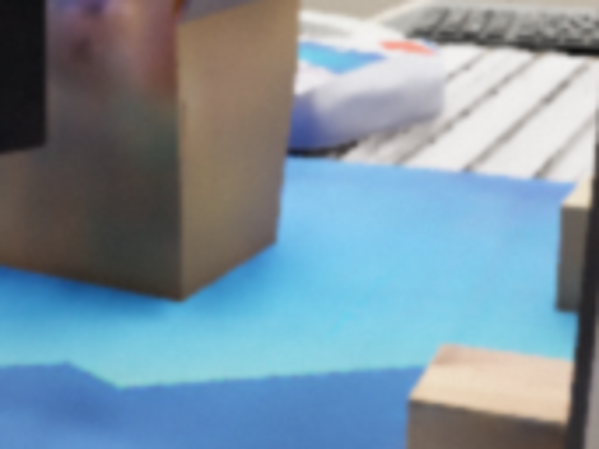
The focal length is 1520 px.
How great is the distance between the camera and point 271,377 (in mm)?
588

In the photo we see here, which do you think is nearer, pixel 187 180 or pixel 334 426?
pixel 334 426

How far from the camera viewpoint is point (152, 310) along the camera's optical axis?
65.1 centimetres

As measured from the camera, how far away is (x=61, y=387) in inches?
22.62

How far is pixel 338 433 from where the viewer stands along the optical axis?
1.783 feet

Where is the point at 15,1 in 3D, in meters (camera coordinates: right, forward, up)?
(-0.094, 0.495, 0.073)

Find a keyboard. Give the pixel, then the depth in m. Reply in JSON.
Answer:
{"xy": [516, 26], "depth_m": 1.272}

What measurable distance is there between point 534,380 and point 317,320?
185 millimetres

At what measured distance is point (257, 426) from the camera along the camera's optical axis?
54.7 centimetres

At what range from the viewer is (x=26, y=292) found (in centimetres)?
66.8

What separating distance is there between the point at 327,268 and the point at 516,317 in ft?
0.320

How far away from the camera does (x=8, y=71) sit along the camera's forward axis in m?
0.500

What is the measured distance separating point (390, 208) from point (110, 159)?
0.194 m

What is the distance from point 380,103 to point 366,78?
0.017 m

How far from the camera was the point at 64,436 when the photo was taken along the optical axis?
0.536m

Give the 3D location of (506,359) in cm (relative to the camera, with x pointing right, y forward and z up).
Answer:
(6.5, 48.7, -4.3)
